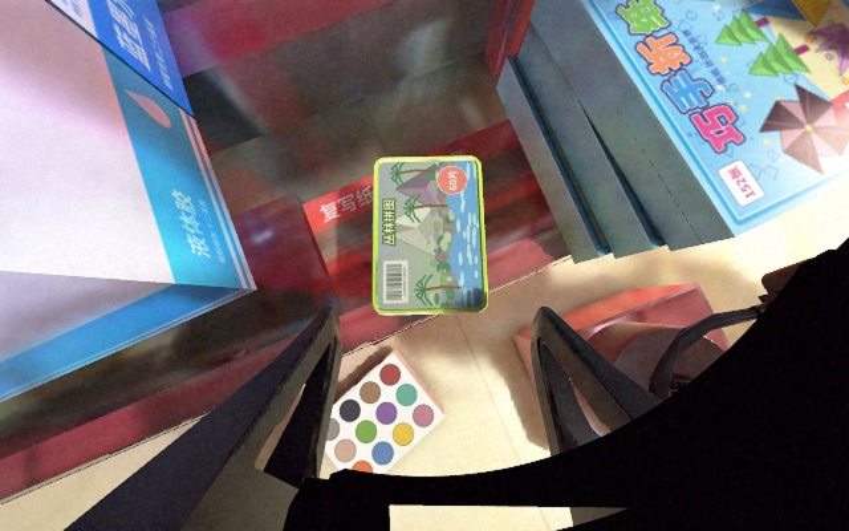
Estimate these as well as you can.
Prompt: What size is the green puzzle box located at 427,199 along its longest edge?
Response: about 9.4 centimetres

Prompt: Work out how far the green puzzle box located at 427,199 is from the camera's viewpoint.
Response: about 16.0 centimetres

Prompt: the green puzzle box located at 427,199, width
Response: about 6.4 centimetres

